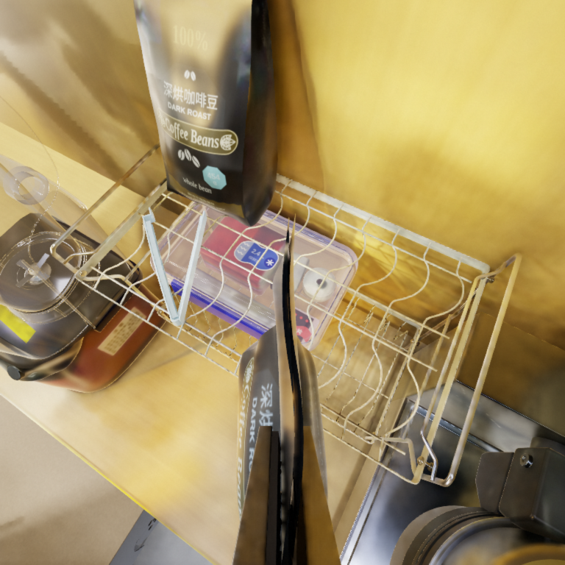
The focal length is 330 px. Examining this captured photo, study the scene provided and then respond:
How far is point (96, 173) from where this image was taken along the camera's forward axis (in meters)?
0.794

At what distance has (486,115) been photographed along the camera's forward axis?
246 millimetres

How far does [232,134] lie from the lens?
307 mm

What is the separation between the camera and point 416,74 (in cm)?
24.9

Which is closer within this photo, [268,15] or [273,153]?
[268,15]

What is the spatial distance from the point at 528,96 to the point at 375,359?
0.464m

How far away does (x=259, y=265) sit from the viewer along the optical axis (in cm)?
45.3

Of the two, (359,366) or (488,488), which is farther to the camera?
(359,366)

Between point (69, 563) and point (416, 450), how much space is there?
867mm

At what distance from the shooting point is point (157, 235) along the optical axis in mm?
720

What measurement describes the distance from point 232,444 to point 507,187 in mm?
517

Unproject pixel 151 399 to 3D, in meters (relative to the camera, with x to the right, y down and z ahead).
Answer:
(-0.229, 0.204, 0.581)

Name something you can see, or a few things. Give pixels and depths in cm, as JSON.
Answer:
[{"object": "black coffee bag", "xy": [188, 47], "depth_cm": 27.6}, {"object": "light blue bag clip", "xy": [148, 228], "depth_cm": 37.9}]

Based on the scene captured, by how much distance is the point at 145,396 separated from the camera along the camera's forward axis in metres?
0.583

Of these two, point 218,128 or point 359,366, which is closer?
point 218,128

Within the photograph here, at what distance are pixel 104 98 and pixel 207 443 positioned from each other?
569 mm

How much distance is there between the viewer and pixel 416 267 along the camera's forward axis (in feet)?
1.447

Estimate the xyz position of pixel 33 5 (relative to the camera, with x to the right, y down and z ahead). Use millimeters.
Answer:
(-312, -347, 417)
